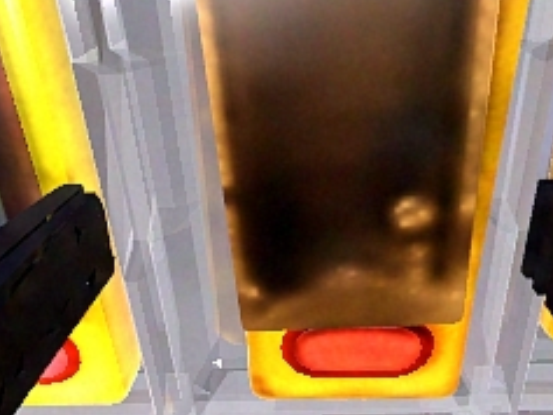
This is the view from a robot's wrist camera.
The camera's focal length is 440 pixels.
**Question:** Tell me the distance between the camera and point (x=283, y=278). No need to be exact. Write numbers in words.
**Answer:** eleven centimetres

**Question:** Please tell me the depth of point (x=276, y=248) as seen from the camera. No need to be exact. Write numbers in words.
**Answer:** ten centimetres

**Question:** I want to know how far the brown rectangular panel at (x=376, y=33) is from the camera. No need to be exact. Write numbers in words.
**Answer:** eight centimetres

**Question:** What is the distance between the camera and point (x=92, y=343)? No need to be exact. Write numbers in words.
**Answer:** twelve centimetres

**Question:** what is distance of point (x=267, y=106) to the camera
No need to be exact. Write numbers in words.
**Answer:** nine centimetres

**Question:** For my depth test, please say which of point (x=313, y=31) and point (x=358, y=388) is the farther object.
**Answer:** point (x=358, y=388)

**Question:** Estimate the camera's range to point (x=73, y=87). No need to be exact. Write numbers in words.
**Answer:** ten centimetres

